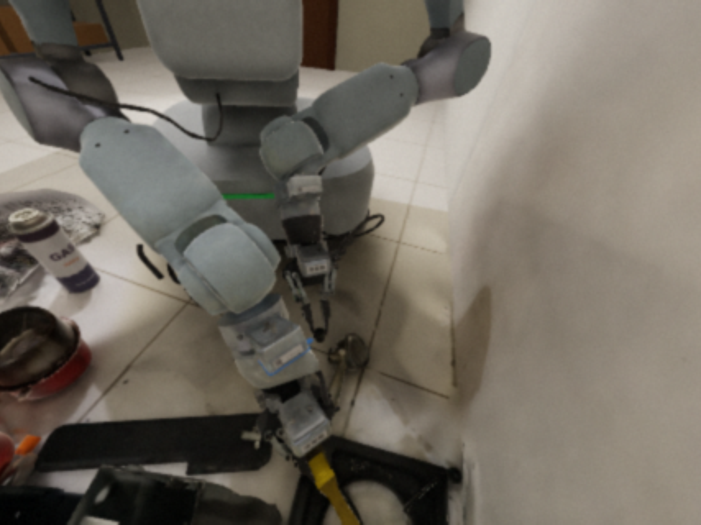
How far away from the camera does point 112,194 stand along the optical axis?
265 mm

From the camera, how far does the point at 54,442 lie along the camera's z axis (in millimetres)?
376

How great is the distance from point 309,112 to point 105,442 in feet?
1.955

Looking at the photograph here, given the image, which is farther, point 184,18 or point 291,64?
point 291,64

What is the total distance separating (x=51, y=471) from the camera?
35.5cm

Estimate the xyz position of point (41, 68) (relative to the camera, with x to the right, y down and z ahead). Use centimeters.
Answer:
(-37.6, -23.5, 29.9)

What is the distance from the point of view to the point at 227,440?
412mm

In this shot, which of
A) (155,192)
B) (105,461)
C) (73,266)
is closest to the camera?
(155,192)

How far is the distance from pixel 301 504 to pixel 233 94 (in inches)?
24.98

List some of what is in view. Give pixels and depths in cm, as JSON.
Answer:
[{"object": "long black cover", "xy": [192, 437], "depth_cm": 40.7}, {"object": "red black round container", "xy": [54, 358], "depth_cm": 39.6}, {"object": "gas canister", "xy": [66, 266], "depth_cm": 51.8}, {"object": "grey metal fitting", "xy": [347, 351], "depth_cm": 50.0}, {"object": "black square tray", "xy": [406, 471], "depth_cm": 42.2}]

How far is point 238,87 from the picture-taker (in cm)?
43.4

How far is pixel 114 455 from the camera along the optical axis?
376 mm

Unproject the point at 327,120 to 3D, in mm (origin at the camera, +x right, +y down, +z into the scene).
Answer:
(-42, -222, 427)

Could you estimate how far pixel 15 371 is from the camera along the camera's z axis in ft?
1.170

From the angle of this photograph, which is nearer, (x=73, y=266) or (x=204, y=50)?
(x=204, y=50)

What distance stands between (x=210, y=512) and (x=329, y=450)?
7.97 inches

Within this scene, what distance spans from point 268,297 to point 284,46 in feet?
1.117

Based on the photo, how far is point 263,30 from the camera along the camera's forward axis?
349 millimetres
